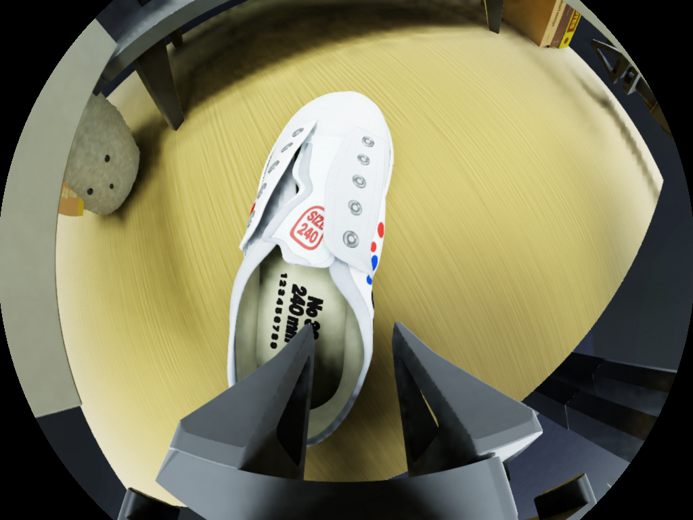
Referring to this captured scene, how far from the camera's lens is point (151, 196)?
191 mm

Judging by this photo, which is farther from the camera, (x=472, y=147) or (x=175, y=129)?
(x=175, y=129)

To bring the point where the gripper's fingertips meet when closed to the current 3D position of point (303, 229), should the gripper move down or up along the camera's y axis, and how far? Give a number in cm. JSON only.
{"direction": "up", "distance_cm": 4.9}

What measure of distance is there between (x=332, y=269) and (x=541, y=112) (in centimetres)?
30.7

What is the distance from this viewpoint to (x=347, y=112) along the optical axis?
140 millimetres

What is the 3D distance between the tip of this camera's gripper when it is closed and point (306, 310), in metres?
0.05

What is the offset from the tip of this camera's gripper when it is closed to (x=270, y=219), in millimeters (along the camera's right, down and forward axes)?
(-40, -54, 0)

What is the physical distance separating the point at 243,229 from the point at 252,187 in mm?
36

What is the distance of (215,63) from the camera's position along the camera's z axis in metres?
0.22

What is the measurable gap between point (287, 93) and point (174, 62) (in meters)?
0.29

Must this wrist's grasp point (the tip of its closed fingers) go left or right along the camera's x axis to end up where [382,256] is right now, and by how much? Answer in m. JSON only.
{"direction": "right", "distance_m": 0.022}

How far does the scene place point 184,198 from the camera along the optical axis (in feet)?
0.61

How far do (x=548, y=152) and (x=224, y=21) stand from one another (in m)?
0.57

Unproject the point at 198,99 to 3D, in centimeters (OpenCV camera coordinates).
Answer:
(-18.1, -19.7, 20.9)

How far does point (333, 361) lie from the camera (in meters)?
0.14

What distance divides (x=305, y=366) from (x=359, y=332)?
1.51 inches

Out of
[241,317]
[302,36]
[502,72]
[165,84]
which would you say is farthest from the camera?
[302,36]

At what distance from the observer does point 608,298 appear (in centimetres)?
14.5

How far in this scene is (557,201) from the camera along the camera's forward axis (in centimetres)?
16.5

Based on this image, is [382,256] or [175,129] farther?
[175,129]

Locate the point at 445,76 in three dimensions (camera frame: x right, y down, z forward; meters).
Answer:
(0.108, -0.199, 0.192)

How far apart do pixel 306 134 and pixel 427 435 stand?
159mm

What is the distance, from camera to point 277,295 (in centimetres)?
15.2

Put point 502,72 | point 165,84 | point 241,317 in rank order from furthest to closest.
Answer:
1. point 502,72
2. point 165,84
3. point 241,317

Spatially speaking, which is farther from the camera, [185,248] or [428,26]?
[428,26]

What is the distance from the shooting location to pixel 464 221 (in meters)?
0.17

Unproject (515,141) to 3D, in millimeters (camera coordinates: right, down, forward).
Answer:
(166, -116, 176)
